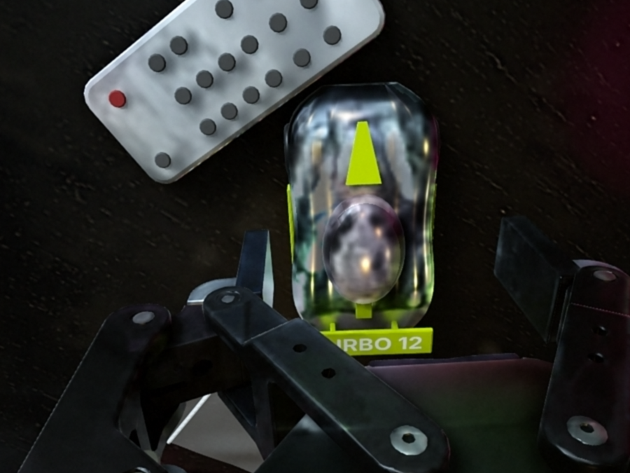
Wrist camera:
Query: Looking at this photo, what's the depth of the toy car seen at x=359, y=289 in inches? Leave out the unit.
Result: 7.4
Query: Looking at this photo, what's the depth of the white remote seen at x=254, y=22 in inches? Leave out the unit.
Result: 6.6
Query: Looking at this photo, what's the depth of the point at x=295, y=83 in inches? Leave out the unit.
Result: 6.9
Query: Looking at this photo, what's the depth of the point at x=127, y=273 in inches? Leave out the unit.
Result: 8.7
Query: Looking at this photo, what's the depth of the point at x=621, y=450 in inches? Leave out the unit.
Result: 3.0
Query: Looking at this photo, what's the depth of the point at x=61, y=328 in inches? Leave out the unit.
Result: 9.2
